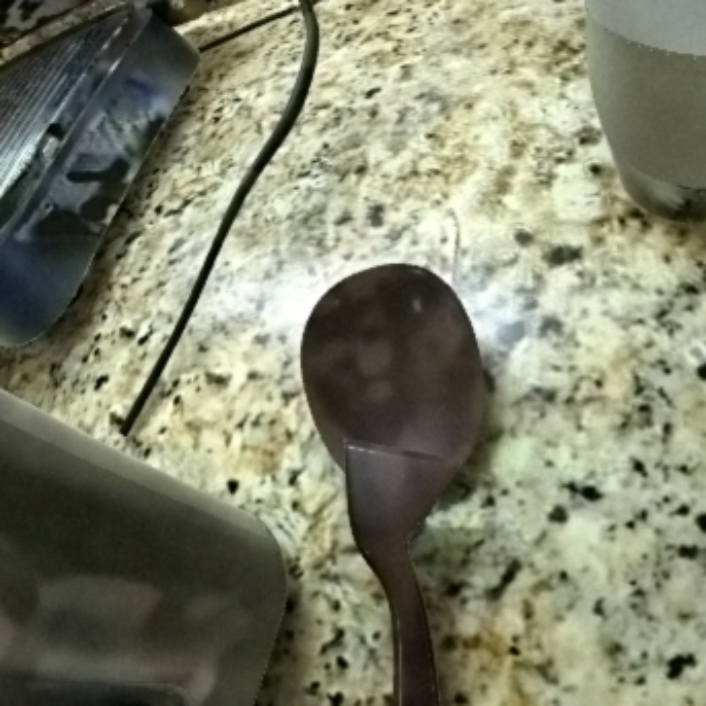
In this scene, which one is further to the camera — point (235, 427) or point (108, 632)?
point (235, 427)

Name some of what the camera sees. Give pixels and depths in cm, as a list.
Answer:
- dark brown serving spoon [381, 320]: 24.2 cm

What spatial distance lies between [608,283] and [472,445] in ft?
0.295

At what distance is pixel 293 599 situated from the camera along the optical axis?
0.705 ft

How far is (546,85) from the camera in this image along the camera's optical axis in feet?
0.966

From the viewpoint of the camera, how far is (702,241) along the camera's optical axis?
22.0 centimetres

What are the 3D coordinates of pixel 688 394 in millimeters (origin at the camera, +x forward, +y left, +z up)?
(196, -124, -14)

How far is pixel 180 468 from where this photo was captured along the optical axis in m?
0.264

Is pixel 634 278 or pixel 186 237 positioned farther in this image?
pixel 186 237

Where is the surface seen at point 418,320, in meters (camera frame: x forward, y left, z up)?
(0.237, -0.026, 0.013)

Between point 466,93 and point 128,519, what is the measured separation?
0.285 m

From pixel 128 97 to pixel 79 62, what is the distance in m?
0.051

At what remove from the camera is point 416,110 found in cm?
32.0

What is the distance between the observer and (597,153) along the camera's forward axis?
0.856 ft

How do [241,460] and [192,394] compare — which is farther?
[192,394]

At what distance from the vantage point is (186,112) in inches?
16.49

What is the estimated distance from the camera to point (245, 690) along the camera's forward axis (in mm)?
178

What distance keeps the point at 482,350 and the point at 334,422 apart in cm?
6.6
